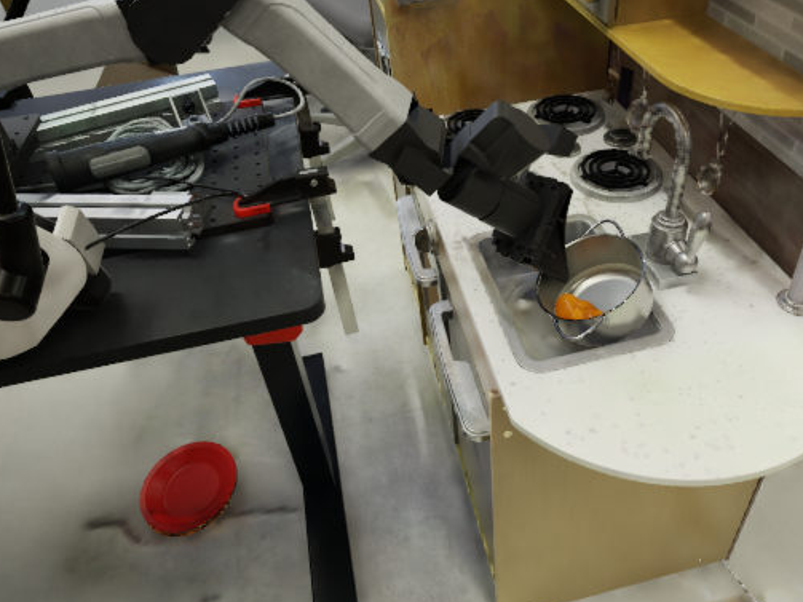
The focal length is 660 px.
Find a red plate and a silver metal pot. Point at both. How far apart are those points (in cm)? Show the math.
Red plate: at (182, 475), depth ≈ 125.9 cm
Silver metal pot: at (605, 269), depth ≈ 81.8 cm
Offset in the image plane ≈ 80.8 cm
Depth offset = 125.9 − 81.8 = 44.1 cm
Total distance = √(offset in the image plane² + depth offset²) = √(80.8² + 44.1²) = 92.1 cm
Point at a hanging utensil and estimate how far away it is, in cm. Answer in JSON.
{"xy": [706, 176], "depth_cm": 83.6}
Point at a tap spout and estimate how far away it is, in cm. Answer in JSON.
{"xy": [682, 122], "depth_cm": 71.9}
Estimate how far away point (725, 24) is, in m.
0.782
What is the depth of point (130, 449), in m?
1.344
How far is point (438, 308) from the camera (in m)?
0.975
